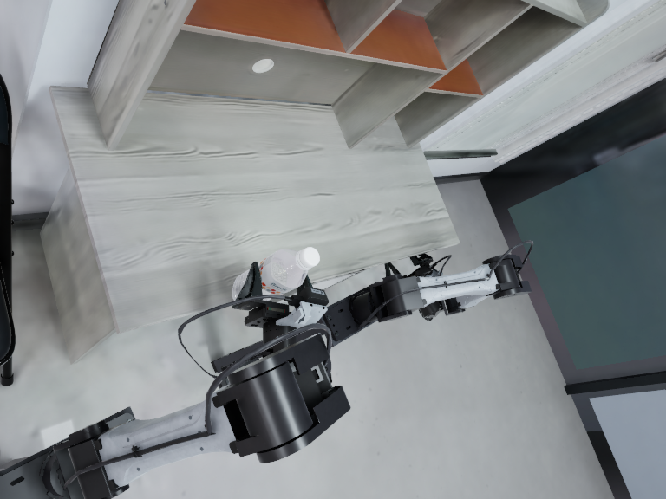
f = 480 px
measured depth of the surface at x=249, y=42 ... 3.0 feet
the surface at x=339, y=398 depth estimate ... 1.7 feet
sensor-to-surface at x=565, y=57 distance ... 5.1 feet
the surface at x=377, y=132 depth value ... 4.6 feet
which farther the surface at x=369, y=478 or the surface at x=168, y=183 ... The surface at x=369, y=478
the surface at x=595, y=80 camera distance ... 6.8 feet
